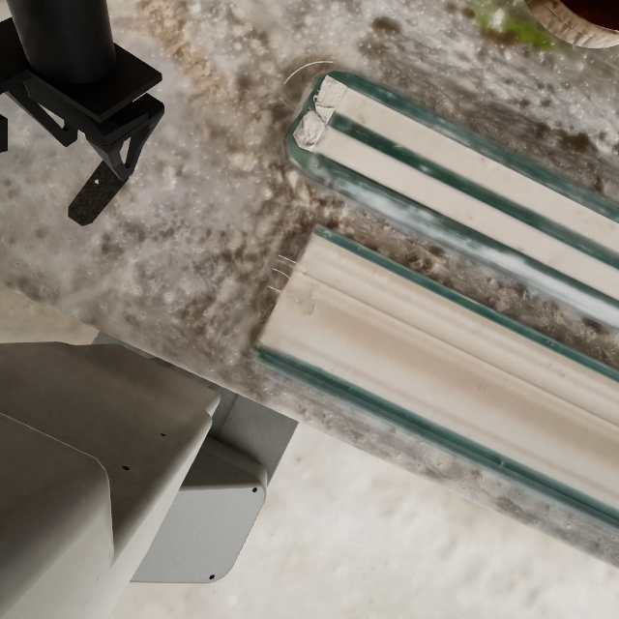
Determine the distance from the spot at <42, 537> to the long narrow strip near <522, 225>. Use a full sentence.
The segment joining the spot at <42, 537> and the long narrow strip near <522, 225> has a length of 475 millimeters.
Determine the distance from the wide molding strip near <465, 388> to the flat black plate near <79, 212>. Use a full sentence.
The segment joining the wide molding strip near <465, 388> and the flat black plate near <79, 212> has a length of 430 millimeters.
Determine the distance from the spot at <401, 314> to the spot at <530, 332>. Use a full sentence.
The segment joining the spot at <401, 314> and the spot at <530, 332> has a length of 139 millimeters.
Determine the distance from the spot at <392, 279> to the spot at <523, 445>. Use a full sentence.
The segment joining the spot at <392, 279> and the spot at <523, 445> has a length of 218 millimeters.
Determine the distance from the spot at <570, 347> to the spot at <461, 180>. Use a full sentence.
The segment joining the spot at <570, 347> and the spot at <461, 180> has a length of 216 millimeters.
Quick one: depth of the long narrow strip near <522, 225>? Use a full sentence.
The distance from the camera to the long narrow strip near <522, 225> is 434 millimeters.
